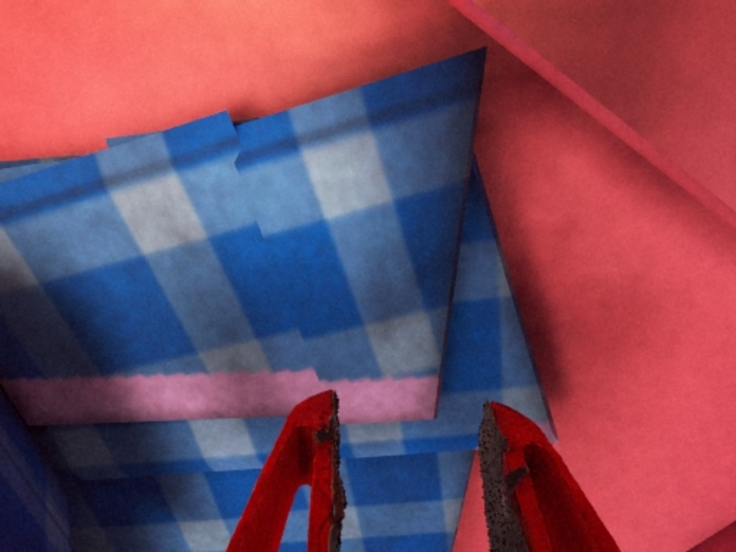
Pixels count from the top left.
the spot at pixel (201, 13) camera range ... 10.5 centimeters.
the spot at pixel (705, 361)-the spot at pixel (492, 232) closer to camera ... The spot at pixel (492, 232).
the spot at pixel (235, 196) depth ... 10.4 centimeters.
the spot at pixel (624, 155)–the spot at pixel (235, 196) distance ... 8.2 centimeters.
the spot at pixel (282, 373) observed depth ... 12.3 centimeters.
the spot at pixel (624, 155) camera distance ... 11.4 centimeters.
